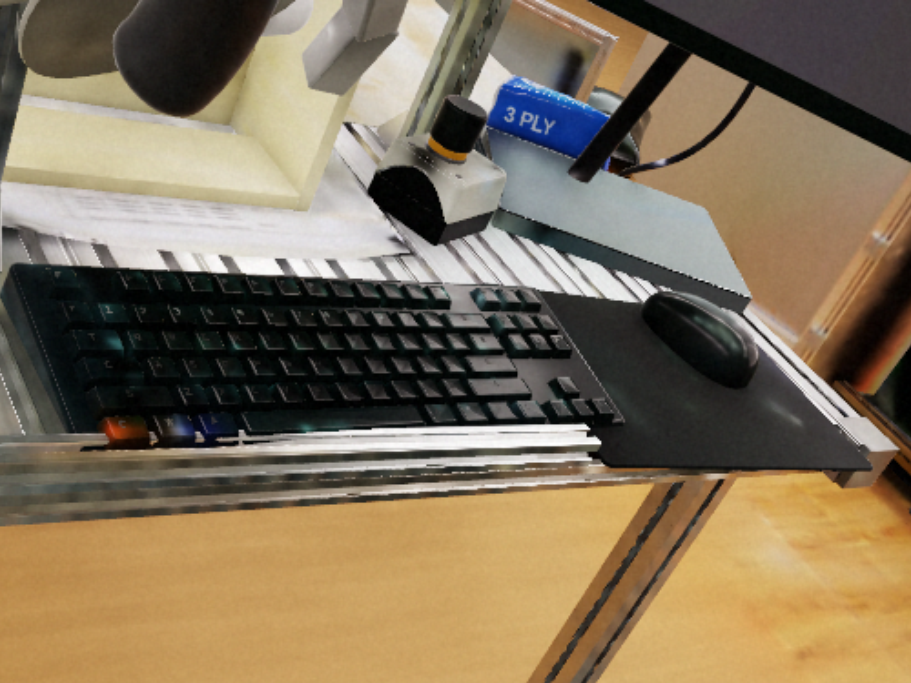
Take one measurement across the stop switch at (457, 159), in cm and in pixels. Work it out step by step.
Physical size ≈ 10.0 cm
Opposite edges: (408, 229), (488, 117)
Size in pixels = sqrt((488 - 408)^2 + (229 - 117)^2) = 138 px
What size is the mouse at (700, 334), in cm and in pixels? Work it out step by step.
Physical size ≈ 10.0 cm
Opposite edges: (647, 298), (755, 371)
Size in pixels = sqrt((755 - 647)^2 + (371 - 298)^2) = 130 px
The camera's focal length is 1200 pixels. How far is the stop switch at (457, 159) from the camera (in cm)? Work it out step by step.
Depth = focal length * physical size / size in pixels = 1200 * 10.0 / 138 = 87.0 cm
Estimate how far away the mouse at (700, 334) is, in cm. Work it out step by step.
Depth = focal length * physical size / size in pixels = 1200 * 10.0 / 130 = 92.3 cm
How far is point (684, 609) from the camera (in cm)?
196.3
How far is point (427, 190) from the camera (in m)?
0.875
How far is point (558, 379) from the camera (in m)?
0.758
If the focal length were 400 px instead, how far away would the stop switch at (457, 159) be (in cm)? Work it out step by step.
Depth = focal length * physical size / size in pixels = 400 * 10.0 / 138 = 29.0 cm
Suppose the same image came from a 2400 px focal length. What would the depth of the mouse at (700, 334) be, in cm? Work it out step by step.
Depth = focal length * physical size / size in pixels = 2400 * 10.0 / 130 = 184.6 cm
